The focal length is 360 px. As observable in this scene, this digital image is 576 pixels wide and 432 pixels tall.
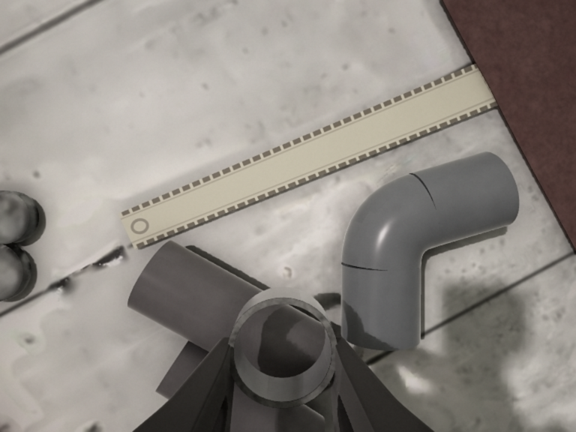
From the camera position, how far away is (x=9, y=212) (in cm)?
14.5

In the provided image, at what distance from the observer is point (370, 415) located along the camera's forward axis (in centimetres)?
6.5

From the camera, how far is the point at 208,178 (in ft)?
0.494

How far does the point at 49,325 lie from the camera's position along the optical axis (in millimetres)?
154

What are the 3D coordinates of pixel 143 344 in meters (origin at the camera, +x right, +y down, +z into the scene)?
(-0.061, 0.055, 0.154)

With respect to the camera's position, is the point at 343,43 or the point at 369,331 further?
the point at 343,43

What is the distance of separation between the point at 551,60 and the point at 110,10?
0.184 metres

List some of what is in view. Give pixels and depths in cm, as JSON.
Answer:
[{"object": "long flat beige strip", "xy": [378, 126], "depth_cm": 15.1}, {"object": "grey pipe elbow", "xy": [412, 228], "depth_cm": 12.4}, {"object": "grey ring coupling", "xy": [304, 390], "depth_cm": 9.9}]

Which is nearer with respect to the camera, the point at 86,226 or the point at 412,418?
the point at 412,418

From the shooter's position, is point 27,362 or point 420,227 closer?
point 420,227

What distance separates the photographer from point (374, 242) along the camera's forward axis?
4.94 inches

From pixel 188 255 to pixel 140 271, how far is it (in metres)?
0.033

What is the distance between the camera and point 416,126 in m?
0.151

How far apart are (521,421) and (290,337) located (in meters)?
0.113

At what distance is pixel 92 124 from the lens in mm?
152

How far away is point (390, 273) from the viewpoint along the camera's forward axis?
0.124m

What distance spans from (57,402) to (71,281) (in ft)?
0.170

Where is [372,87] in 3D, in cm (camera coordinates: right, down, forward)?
(3.5, -5.4, 15.3)
